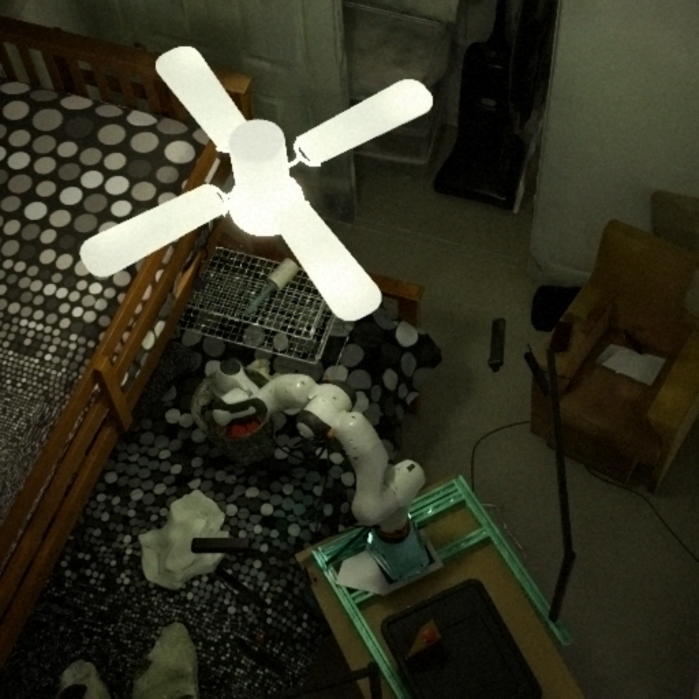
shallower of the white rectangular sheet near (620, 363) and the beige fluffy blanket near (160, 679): The beige fluffy blanket.
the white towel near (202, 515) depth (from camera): 435cm.
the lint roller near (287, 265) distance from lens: 445cm.
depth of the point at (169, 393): 469cm.
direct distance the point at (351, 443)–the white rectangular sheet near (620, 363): 157cm.
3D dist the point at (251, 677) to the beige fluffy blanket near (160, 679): 31cm.
